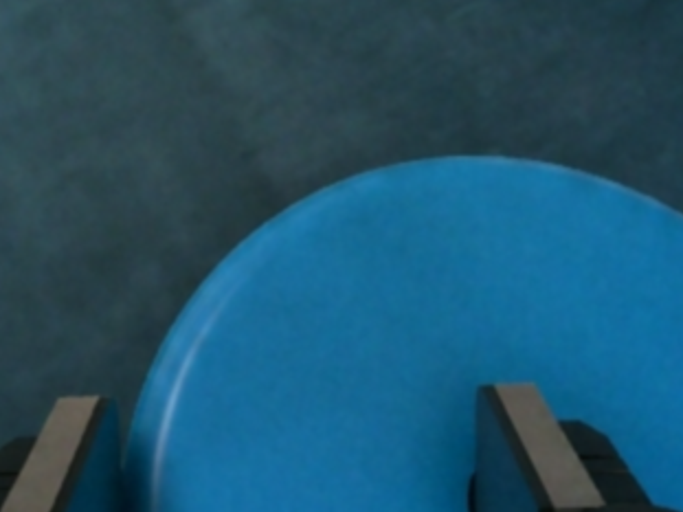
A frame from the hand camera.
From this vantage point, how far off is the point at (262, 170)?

I'd say 8.9 inches.

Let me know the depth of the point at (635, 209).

It's 7.0 inches away.

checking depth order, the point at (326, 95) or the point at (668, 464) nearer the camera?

That would be the point at (668, 464).

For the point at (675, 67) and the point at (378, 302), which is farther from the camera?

The point at (675, 67) is more distant.

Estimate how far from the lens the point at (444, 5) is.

About 9.7 inches.

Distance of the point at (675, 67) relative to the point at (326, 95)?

That's roughly 2.9 inches.

